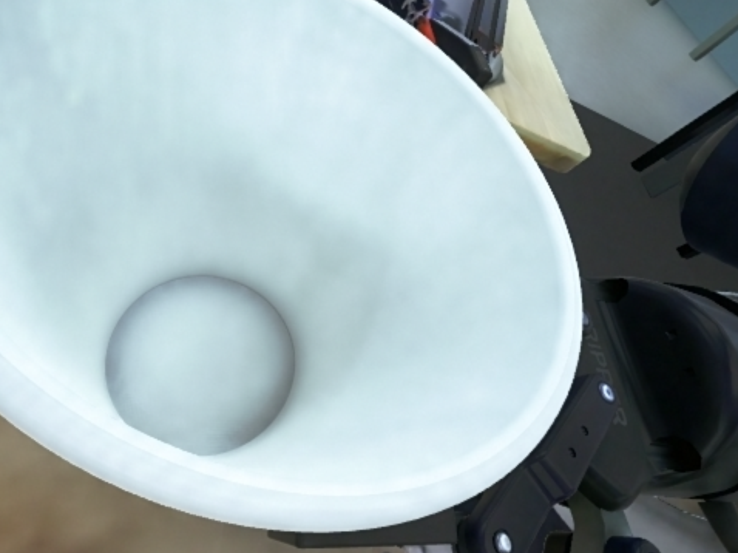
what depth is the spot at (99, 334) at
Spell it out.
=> ten centimetres
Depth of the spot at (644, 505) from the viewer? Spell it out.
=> eighteen centimetres
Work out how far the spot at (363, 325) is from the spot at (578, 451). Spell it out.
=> six centimetres
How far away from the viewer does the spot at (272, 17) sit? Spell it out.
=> seven centimetres
